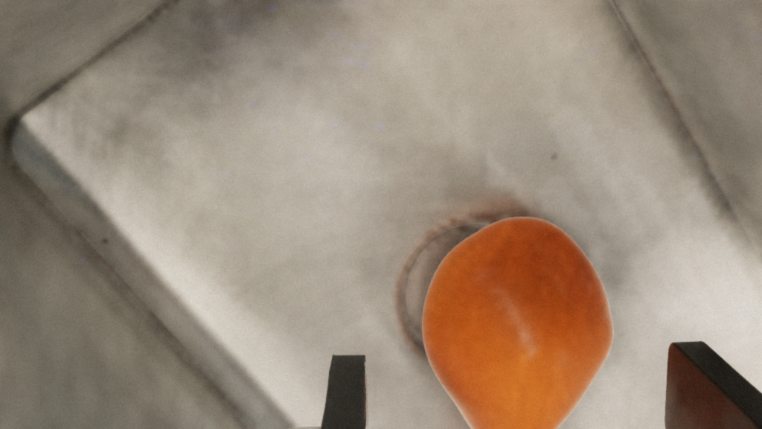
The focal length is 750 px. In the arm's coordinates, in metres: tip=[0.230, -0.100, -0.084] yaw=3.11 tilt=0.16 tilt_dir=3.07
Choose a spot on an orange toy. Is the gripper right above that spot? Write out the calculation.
Orange toy: at (482, 335)
Going straight down, the gripper lands at: (499, 354)
Error right in the image ≈ -0.003 m
Error up in the image ≈ 0.005 m
Image right, in the arm's axes = (cos(yaw), sin(yaw)) = (cos(3.11), sin(3.11)) = (-1.000, 0.032)
Image up, in the arm's axes = (-sin(yaw), cos(yaw)) = (-0.032, -1.000)
Move = error right * image right + error up * image up = -0.003 * (-1.000, 0.032) + 0.005 * (-0.032, -1.000) = (0.003, -0.005) m
Goal = tip + move = (0.230, -0.100) + (0.003, -0.005) = (0.233, -0.105) m
Length of the move = sqrt(0.003^2 + (-0.005)^2) = 0.006 m
Lined up (within 0.02 m)? 0.006 < 0.02, so yes
